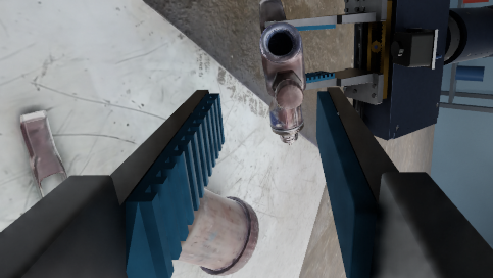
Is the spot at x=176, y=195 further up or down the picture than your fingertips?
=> In the picture, the spot at x=176, y=195 appears further down.
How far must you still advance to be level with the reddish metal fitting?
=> Only counting the approach direction, the reddish metal fitting is forward of the fingertip plane by 3.0 centimetres.
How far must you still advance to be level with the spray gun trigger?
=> Only counting the approach direction, the spray gun trigger is forward of the fingertip plane by 13.1 centimetres.
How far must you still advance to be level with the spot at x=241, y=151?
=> Only counting the approach direction, the spot at x=241, y=151 is forward of the fingertip plane by 33.4 centimetres.
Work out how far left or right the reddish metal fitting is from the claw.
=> The TCP must translate sideways to align with the reddish metal fitting, by 0.6 centimetres to the right.
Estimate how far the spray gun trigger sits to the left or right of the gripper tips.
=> The off-center distance of the spray gun trigger from the gripper centerline is 20.6 centimetres to the left.
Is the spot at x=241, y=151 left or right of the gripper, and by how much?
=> The left/right gap between the gripper fingers and the spot at x=241, y=151 measures 6.5 centimetres to the left.
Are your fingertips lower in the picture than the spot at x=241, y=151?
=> No.
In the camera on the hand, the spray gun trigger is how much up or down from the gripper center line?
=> To line the gripper up with the spray gun trigger in its own frame, it must move 8.6 centimetres down.
